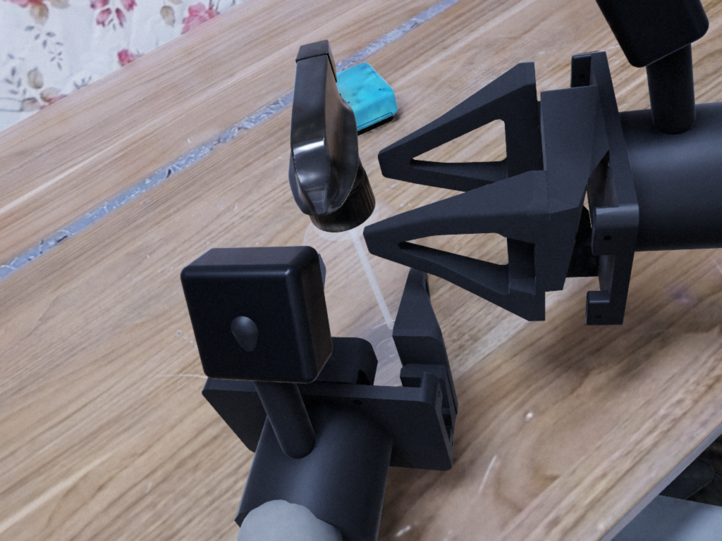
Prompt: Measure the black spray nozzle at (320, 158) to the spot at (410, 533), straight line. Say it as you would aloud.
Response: one hundred ninety-four millimetres

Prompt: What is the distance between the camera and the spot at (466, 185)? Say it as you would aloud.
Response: two hundred eighty-nine millimetres

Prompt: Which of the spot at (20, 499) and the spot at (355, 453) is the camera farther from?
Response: the spot at (20, 499)

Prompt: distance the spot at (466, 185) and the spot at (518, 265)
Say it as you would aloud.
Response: sixty-eight millimetres

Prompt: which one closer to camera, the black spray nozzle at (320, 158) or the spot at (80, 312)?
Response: the black spray nozzle at (320, 158)

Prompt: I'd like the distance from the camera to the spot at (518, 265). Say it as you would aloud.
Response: two hundred thirty-five millimetres

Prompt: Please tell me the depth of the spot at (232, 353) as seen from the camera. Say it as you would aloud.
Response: one hundred ninety-five millimetres

